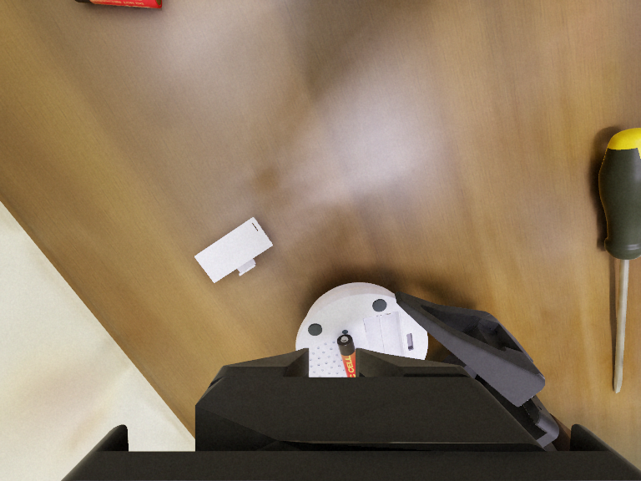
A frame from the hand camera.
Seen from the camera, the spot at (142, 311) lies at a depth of 22.3 centimetres.
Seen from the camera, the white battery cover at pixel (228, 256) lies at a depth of 20.7 centimetres.
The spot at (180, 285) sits 21.7 centimetres from the camera.
